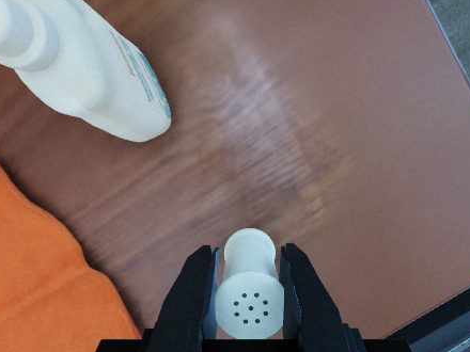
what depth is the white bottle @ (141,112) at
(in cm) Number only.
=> 11.4
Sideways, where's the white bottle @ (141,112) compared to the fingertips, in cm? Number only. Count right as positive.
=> -4.8
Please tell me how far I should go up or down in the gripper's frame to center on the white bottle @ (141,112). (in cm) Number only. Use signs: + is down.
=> -5.9
